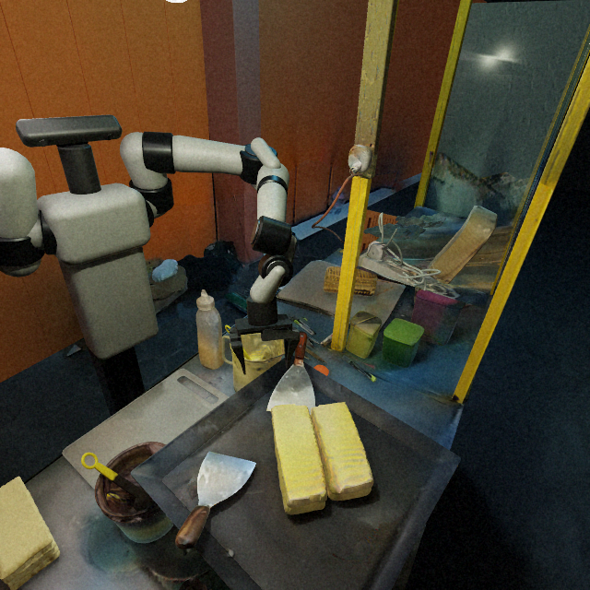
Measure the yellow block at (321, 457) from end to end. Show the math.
True span ≈ 15.8 cm
Opposite edges: (312, 407), (329, 497)
Apparent span = √((329 − 312)² + (497 − 407)²) = 92 px
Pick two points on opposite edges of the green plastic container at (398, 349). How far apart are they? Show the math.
True span ≈ 10.3 cm
Opposite edges: (382, 350), (416, 352)
Apparent span = √((416 − 382)² + (352 − 350)²) = 34 px
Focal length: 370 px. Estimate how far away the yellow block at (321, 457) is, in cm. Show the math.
Distance = focal length × true span ÷ apparent span = 370 × 15.8 ÷ 92 = 63.5 cm
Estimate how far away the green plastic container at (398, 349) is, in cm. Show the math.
Distance = focal length × true span ÷ apparent span = 370 × 10.3 ÷ 34 = 112.1 cm
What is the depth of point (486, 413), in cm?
202.5
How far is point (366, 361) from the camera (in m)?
1.068
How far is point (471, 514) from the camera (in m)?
1.557
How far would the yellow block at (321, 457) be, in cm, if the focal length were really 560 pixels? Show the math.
Distance = focal length × true span ÷ apparent span = 560 × 15.8 ÷ 92 = 96.2 cm
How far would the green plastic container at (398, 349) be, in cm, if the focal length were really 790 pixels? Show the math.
Distance = focal length × true span ÷ apparent span = 790 × 10.3 ÷ 34 = 239.3 cm
